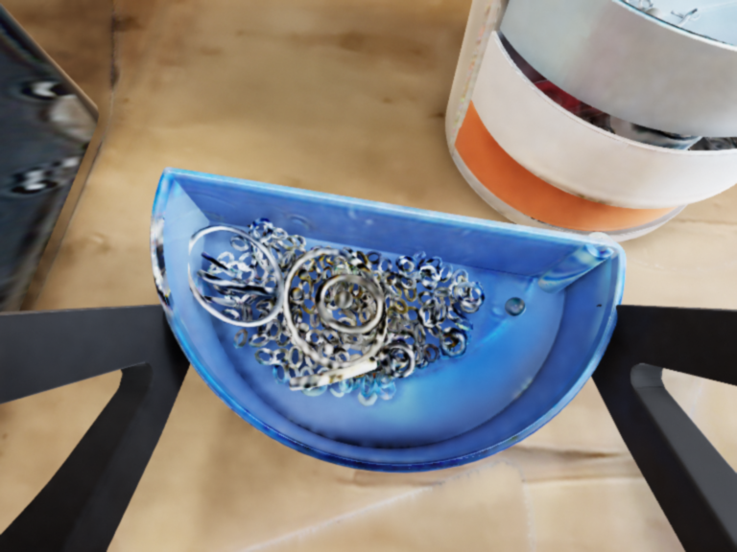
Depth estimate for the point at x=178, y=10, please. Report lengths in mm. 189
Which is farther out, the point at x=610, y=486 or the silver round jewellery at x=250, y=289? point at x=610, y=486
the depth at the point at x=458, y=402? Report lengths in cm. 9.4
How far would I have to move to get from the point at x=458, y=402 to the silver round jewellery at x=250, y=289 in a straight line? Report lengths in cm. 5.5
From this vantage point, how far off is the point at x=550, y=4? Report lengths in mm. 89
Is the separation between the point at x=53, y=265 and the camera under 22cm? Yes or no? Yes
